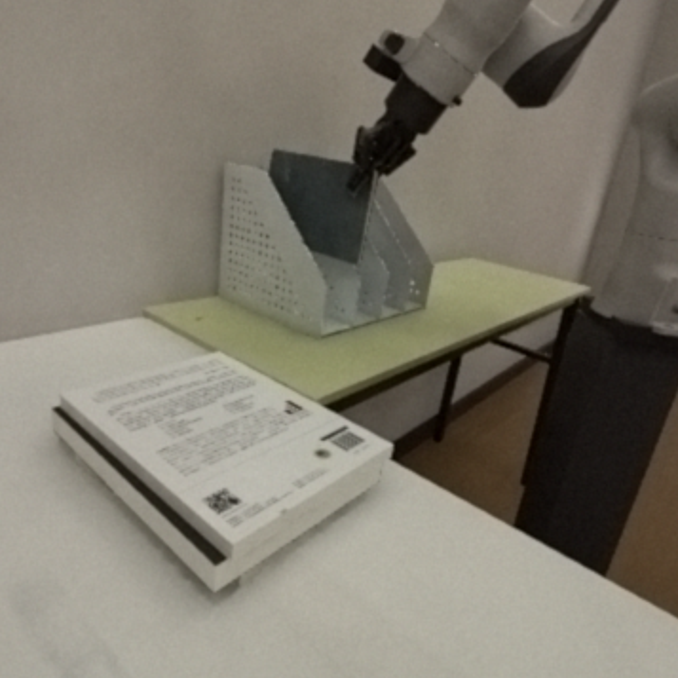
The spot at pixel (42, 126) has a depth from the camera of 64.5 cm.
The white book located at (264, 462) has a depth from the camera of 41.3 cm.
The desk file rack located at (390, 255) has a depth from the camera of 97.0 cm.
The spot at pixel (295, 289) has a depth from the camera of 80.0 cm.
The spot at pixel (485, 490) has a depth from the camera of 167.4 cm.
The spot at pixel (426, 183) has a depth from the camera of 138.4 cm.
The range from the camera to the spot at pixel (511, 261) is 208.0 cm.
